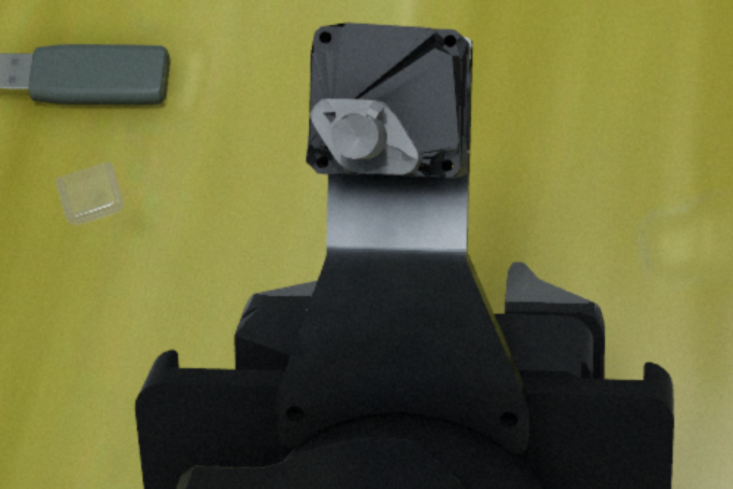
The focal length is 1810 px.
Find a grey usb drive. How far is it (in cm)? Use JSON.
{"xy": [142, 83], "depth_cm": 53.1}
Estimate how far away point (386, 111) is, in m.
0.300
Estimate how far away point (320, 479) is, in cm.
31.0
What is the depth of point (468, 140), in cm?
32.3
